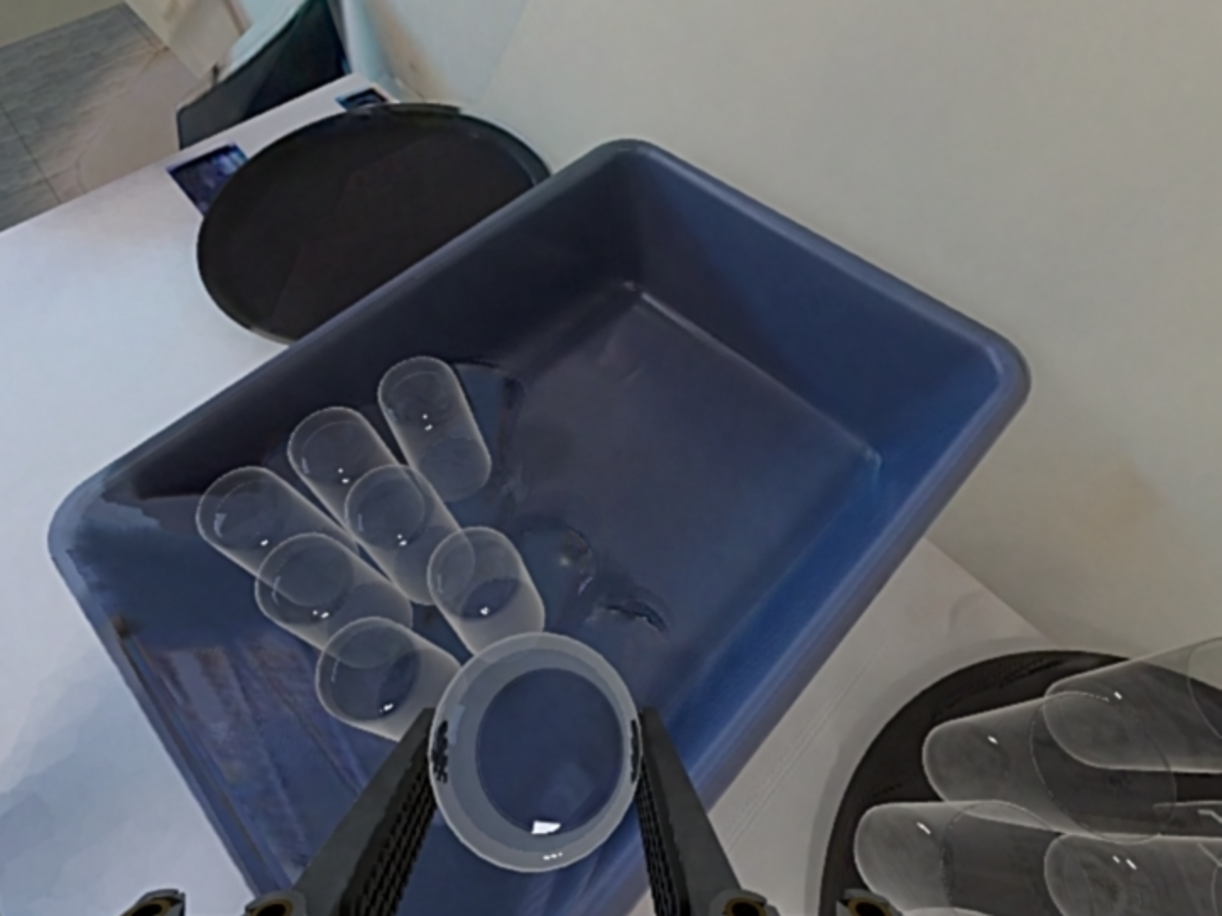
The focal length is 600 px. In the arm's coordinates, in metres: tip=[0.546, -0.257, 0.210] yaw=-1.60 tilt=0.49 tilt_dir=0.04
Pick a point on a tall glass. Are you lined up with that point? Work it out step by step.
Tall glass: at (1096, 783)
Where the gripper would land: (572, 762)
Offset right in the image ≈ 0.282 m
Offset up in the image ≈ -0.011 m
Image right, in the arm's axes = (cos(yaw), sin(yaw)) = (cos(-1.60), sin(-1.60)) = (-0.029, -1.000)
Image up, in the arm's axes = (-sin(yaw), cos(yaw)) = (1.000, -0.029)
Move = offset right × image right + offset up × image up = 0.282 × (-0.029, -1.000) + (-0.011) × (1.000, -0.029) = (-0.019, -0.282) m
New position = tip + move = (0.546, -0.257) + (-0.019, -0.282) = (0.527, -0.539) m
Length of the move = √((-0.019)² + (-0.282)²) = 0.283 m
Lined up (within 0.02 m)? 0.283 ≥ 0.02, so no
